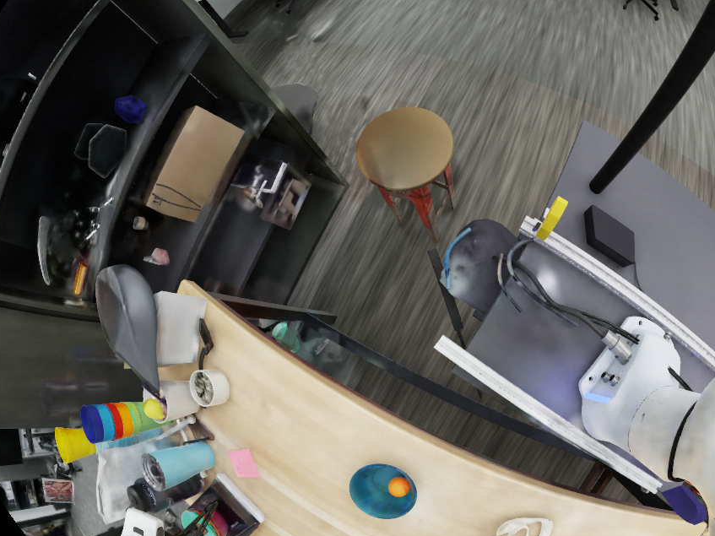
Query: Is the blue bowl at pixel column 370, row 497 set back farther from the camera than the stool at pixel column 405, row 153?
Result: no
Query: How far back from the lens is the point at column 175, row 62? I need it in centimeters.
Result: 71.7 cm
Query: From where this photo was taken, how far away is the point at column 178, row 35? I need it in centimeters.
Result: 74.0 cm
